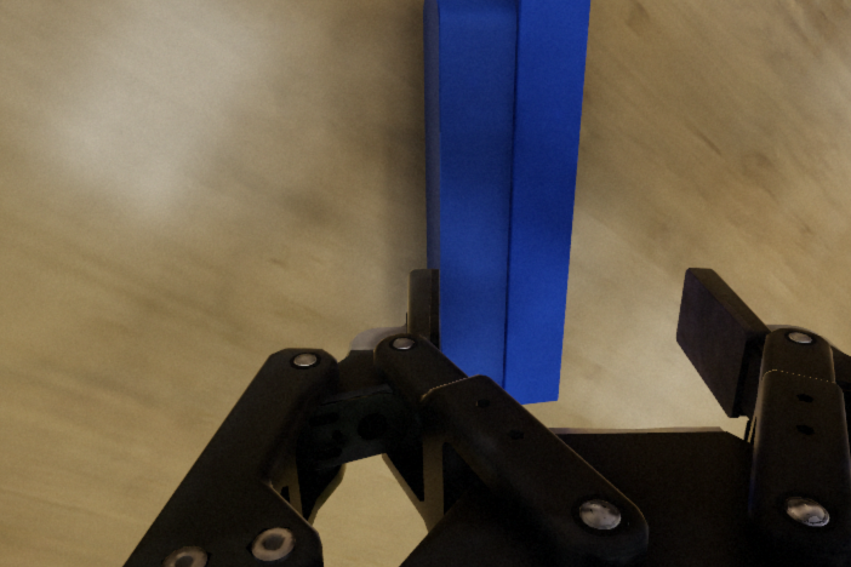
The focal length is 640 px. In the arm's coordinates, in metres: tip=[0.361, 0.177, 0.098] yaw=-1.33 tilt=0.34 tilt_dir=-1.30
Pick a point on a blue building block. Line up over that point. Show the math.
Blue building block: at (500, 167)
Going straight down, the gripper lands at: (527, 271)
Offset right in the picture: about -0.009 m
Offset up in the picture: about 0.032 m
Picture right, in the arm's axes = (cos(yaw), sin(yaw)) = (cos(-1.33), sin(-1.33)) = (0.238, -0.971)
Picture up, in the arm's axes = (-sin(yaw), cos(yaw)) = (0.971, 0.238)
Move = offset right * picture right + offset up * picture up = -0.009 * (0.238, -0.971) + 0.032 * (0.971, 0.238) = (0.029, 0.016) m
New position = tip + move = (0.361, 0.177) + (0.029, 0.016) = (0.390, 0.193) m
Length of the move = sqrt(0.029^2 + 0.016^2) = 0.033 m
Lined up already (within 0.02 m)? 0.033 >= 0.02, so no
